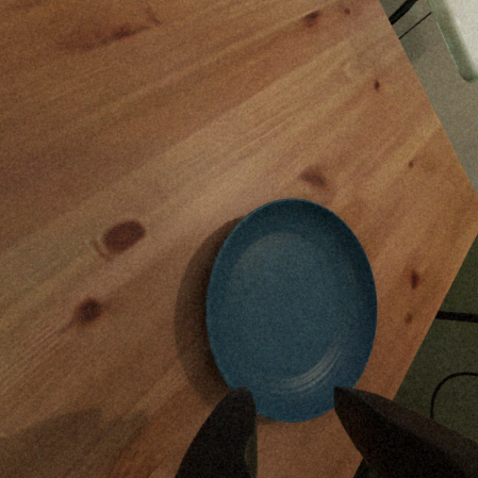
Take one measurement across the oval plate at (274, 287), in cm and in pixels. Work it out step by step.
True span ≈ 19.7 cm
Edges: (291, 198), (291, 422)
Apparent span = 422 - 198 = 224 px
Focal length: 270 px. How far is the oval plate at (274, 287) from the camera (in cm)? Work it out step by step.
Depth = focal length · true span / apparent span = 270 · 19.7 / 224 = 23.7 cm
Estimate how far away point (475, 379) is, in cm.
76.0
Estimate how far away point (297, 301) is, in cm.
27.3
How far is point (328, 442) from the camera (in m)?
0.277
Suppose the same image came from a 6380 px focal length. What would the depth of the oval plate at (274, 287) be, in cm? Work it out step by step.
Depth = focal length · true span / apparent span = 6380 · 19.7 / 224 = 561.1 cm
